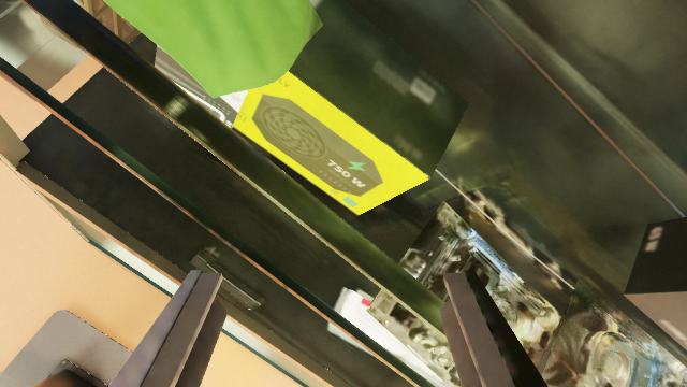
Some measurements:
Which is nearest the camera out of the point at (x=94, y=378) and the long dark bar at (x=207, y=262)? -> the long dark bar at (x=207, y=262)
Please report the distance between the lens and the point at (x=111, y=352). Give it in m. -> about 1.447 m
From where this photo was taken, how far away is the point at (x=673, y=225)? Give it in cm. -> about 38.1 cm
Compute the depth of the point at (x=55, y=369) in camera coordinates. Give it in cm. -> about 137.4 cm
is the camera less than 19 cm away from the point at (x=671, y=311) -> nope
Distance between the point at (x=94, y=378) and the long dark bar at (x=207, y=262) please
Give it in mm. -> about 981 mm
